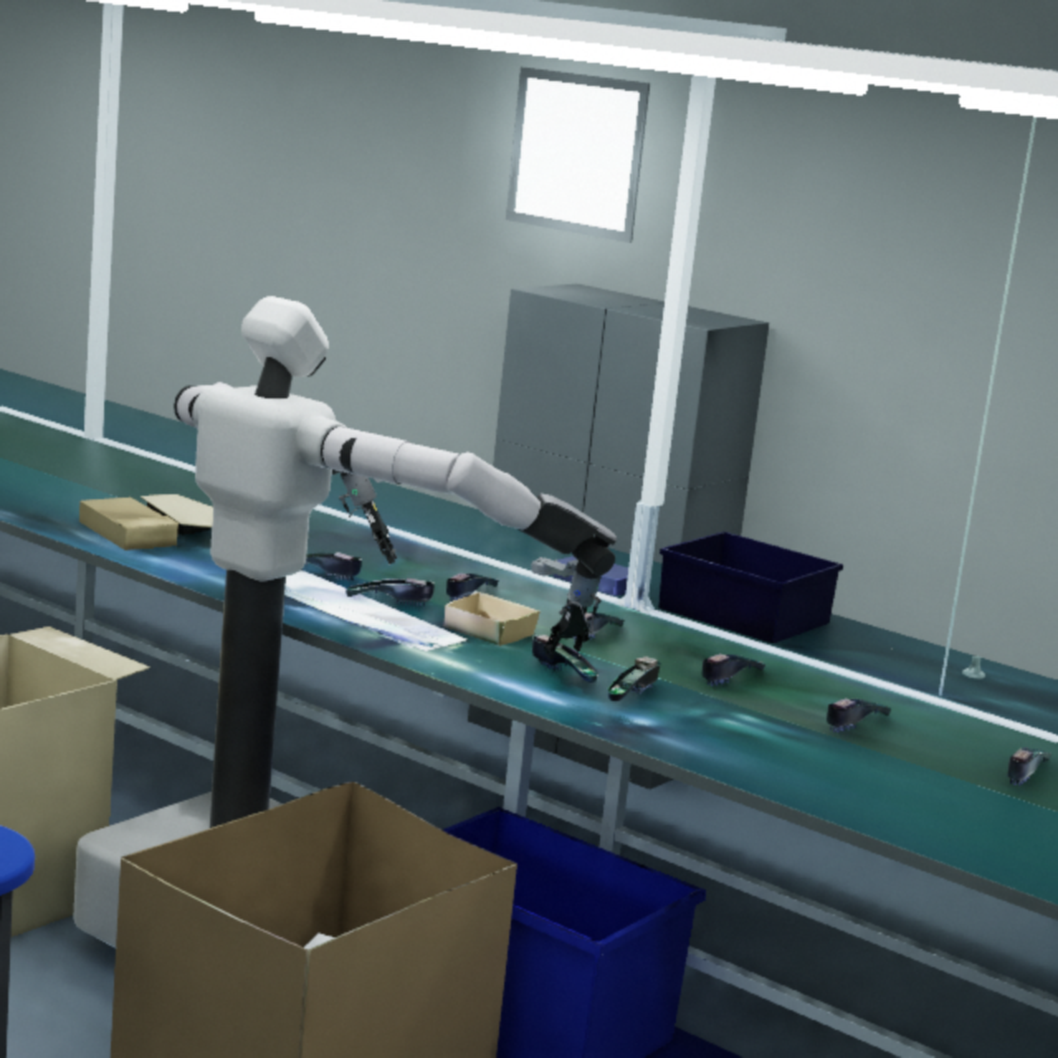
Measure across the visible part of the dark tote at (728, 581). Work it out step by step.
Real size ≈ 42.8 cm
Edge pixels: (662, 563), (831, 610)
Size in the image = √((831 - 662)² + (610 - 563)²) = 175 px
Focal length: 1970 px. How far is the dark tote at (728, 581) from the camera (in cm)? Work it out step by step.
Distance from the camera = focal length · real size / size in the image = 1970 · 42.8 / 175 = 481.8 cm
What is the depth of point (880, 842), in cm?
353.5
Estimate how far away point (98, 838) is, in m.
4.352
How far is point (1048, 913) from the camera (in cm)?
335.4
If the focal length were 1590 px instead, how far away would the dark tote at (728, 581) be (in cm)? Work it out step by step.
Distance from the camera = focal length · real size / size in the image = 1590 · 42.8 / 175 = 388.9 cm
